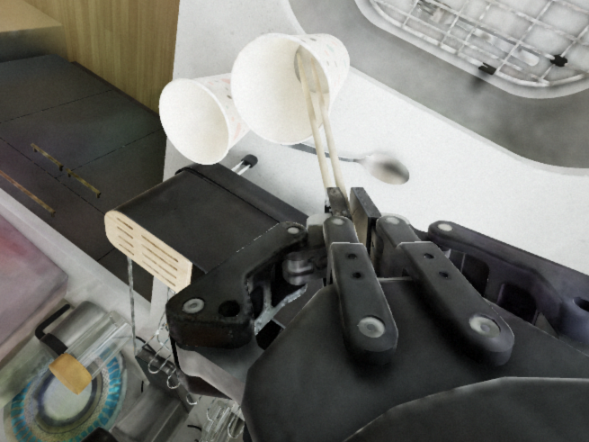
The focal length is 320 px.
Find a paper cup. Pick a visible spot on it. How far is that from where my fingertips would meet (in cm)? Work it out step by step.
Where the fingertips would meet: pixel (344, 205), depth ~ 17.1 cm
Paper cup: pixel (198, 110), depth ~ 36.5 cm
Ahead = object depth - fingertip depth = 36.5 - 17.1 = 19.4 cm
Right of the fingertips ~ -13.3 cm
Down from the fingertips ~ -9.6 cm
Total distance = sqrt(ahead**2 + right**2 + down**2) = sqrt(19.4**2 + (-13.3)**2 + (-9.6)**2) = 25.4 cm
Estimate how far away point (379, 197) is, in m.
0.383
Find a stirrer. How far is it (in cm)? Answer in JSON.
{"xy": [322, 103], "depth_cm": 24.3}
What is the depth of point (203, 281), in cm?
9.2
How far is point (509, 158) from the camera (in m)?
0.299
